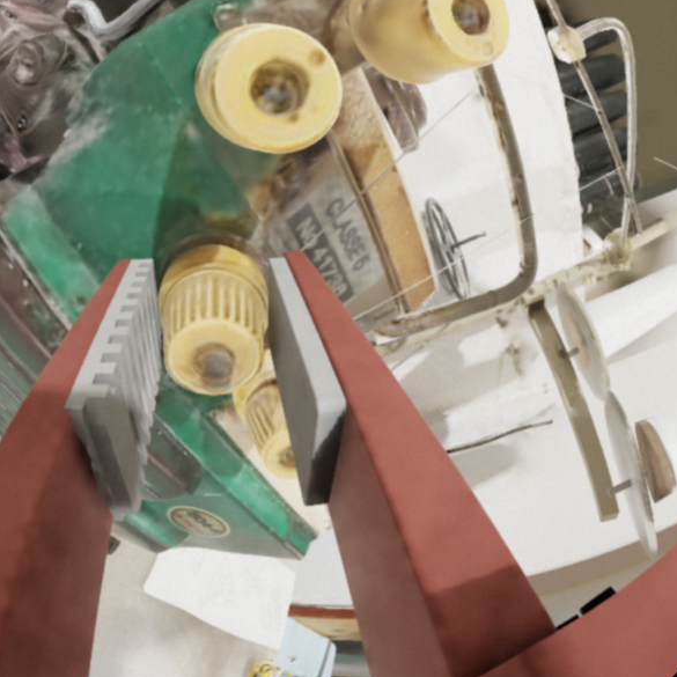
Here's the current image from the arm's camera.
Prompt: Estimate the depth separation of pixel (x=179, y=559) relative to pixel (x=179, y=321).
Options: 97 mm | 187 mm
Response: 187 mm

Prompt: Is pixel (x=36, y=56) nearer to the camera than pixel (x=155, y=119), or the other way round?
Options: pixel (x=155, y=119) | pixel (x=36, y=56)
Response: pixel (x=36, y=56)

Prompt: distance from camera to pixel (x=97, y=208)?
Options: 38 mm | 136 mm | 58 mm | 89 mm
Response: 89 mm

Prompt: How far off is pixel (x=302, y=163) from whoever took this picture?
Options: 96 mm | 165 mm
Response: 96 mm

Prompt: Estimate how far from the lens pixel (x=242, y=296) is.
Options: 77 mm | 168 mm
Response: 77 mm

